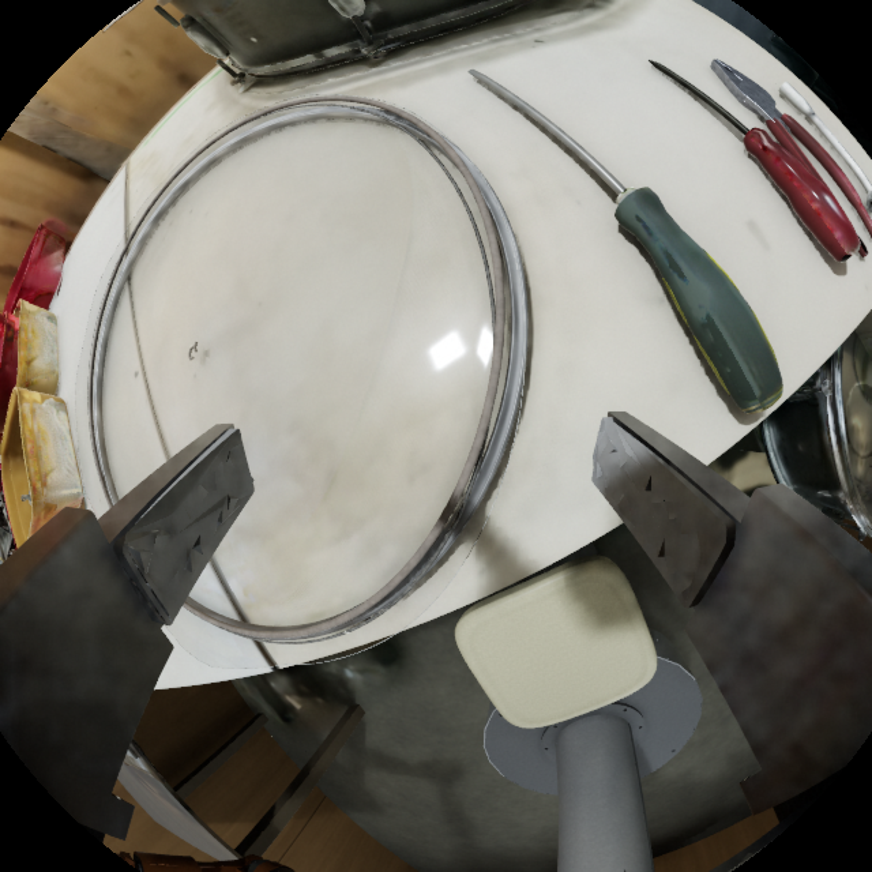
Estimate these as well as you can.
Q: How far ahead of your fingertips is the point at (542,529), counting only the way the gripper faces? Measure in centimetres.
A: 6.6cm
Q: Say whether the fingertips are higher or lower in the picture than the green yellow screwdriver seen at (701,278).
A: lower
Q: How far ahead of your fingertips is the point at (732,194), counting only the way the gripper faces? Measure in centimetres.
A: 10.2cm
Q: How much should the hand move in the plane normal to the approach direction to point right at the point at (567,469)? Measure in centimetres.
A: 6.7cm right and 4.6cm down
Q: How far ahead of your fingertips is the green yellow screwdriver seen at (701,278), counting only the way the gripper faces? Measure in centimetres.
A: 6.3cm
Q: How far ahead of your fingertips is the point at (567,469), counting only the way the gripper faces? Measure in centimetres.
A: 7.4cm
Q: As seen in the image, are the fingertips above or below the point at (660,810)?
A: above
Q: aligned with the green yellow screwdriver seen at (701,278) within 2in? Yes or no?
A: no
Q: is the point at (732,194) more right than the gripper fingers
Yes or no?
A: yes
